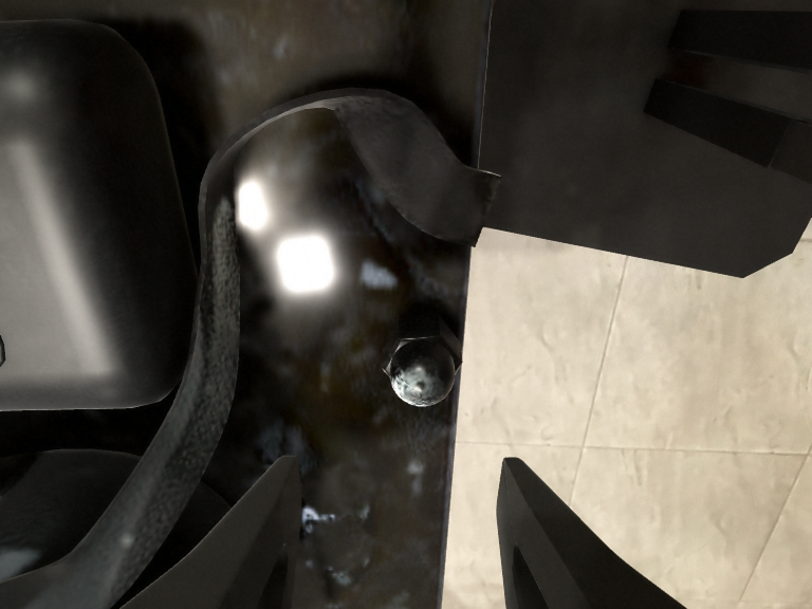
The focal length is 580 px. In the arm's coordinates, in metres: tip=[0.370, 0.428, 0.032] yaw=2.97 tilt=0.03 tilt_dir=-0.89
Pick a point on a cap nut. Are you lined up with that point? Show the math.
Cap nut: pixel (429, 345)
Where the gripper would land: (402, 369)
Offset right in the image ~ 0.007 m
Offset up in the image ~ 0.004 m
Image right, in the arm's axes = (cos(yaw), sin(yaw)) = (cos(2.97), sin(2.97)) = (-0.985, 0.171)
Image up, in the arm's axes = (-sin(yaw), cos(yaw)) = (-0.171, -0.985)
Move = offset right * image right + offset up * image up = 0.007 * (-0.985, 0.171) + 0.004 * (-0.171, -0.985) = (-0.008, -0.003) m
New position = tip + move = (0.370, 0.428) + (-0.008, -0.003) = (0.362, 0.425) m
Length of the move = sqrt((-0.008)**2 + (-0.003)**2) = 0.009 m
Lined up (within 0.02 m)? 0.009 < 0.02, so yes
